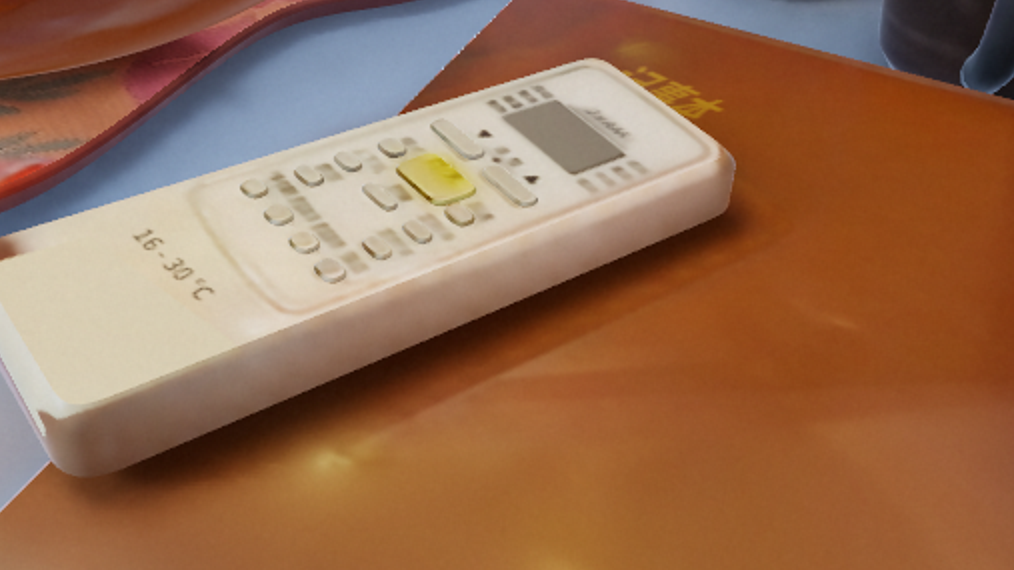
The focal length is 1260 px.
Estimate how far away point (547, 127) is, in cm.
27.9
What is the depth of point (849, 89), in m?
0.342
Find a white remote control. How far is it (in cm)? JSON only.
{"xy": [497, 179], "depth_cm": 25.9}
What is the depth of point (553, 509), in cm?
21.6
